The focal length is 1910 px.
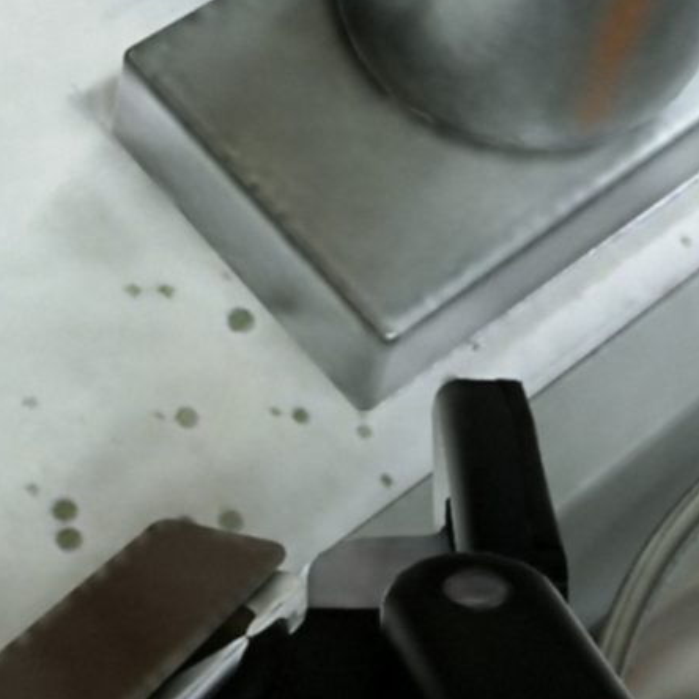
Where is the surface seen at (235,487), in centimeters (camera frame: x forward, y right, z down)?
(22.7, -1.4, 1.6)

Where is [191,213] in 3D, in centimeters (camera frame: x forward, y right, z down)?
(24.1, -2.0, -1.7)

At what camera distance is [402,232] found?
22.7 cm

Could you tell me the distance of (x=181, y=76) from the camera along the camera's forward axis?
232 mm

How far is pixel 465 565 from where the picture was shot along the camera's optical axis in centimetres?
12.8

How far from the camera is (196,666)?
0.112 m

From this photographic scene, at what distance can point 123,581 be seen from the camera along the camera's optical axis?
0.381ft

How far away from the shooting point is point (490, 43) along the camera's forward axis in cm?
21.7

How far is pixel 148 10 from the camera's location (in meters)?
0.257

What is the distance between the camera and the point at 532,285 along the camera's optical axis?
0.245m

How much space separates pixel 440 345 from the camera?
0.235m
